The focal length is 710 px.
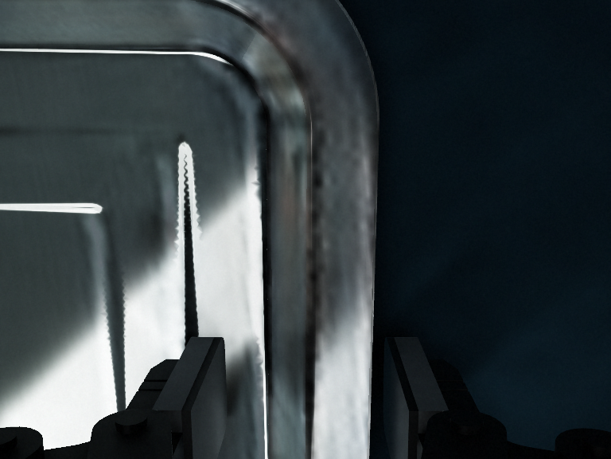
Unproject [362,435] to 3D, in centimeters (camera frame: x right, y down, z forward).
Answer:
(1.1, 4.1, 14.1)

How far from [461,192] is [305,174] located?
0.036 meters

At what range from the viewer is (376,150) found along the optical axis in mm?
128

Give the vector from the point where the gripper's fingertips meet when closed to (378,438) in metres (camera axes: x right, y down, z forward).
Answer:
(0.017, 0.013, 0.011)

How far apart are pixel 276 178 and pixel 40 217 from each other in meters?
0.051

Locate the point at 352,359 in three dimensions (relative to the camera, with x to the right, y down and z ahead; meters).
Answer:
(0.009, 0.025, 0.138)

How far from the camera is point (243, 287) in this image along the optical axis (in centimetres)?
15.1

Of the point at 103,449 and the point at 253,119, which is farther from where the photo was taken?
the point at 253,119

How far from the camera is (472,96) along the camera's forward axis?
14.2 cm

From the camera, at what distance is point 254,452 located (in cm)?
16.0

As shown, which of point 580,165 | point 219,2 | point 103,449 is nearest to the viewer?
point 103,449

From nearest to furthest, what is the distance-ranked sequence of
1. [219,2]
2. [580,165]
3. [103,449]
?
[103,449], [219,2], [580,165]

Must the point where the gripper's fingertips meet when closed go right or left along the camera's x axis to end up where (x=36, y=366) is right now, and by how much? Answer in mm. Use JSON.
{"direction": "left", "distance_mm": 60}

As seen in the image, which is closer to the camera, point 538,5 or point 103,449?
point 103,449

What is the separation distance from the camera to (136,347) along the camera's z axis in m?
0.155

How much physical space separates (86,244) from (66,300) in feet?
0.045

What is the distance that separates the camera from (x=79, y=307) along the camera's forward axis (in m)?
0.154

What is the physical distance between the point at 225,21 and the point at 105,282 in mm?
62

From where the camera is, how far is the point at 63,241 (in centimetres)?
15.1

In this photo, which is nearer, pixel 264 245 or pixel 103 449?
pixel 103 449

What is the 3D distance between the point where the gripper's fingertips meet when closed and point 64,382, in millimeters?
55

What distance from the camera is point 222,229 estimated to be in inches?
5.83

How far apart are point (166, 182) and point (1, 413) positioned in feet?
0.221

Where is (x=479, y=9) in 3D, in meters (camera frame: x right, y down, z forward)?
(0.034, -0.043, 0.138)

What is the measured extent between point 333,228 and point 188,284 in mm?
38

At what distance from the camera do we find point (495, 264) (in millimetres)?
150
